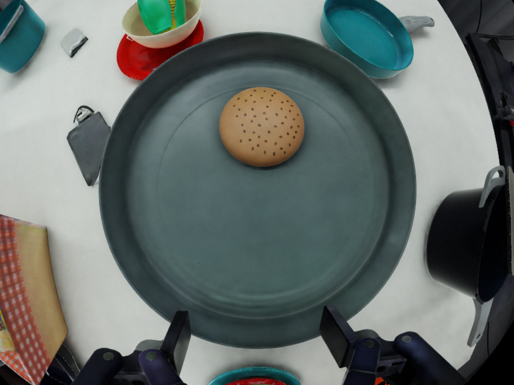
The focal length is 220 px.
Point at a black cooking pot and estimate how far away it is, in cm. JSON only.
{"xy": [468, 250], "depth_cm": 9.7}
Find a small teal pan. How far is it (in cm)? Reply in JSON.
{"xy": [348, 33], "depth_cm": 19.5}
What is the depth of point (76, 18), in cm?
21.8
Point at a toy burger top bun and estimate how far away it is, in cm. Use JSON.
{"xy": [266, 142], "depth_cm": 15.3}
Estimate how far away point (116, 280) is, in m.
0.167
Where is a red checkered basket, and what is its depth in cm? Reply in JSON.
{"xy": [28, 255], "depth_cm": 13.3}
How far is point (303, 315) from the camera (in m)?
0.144
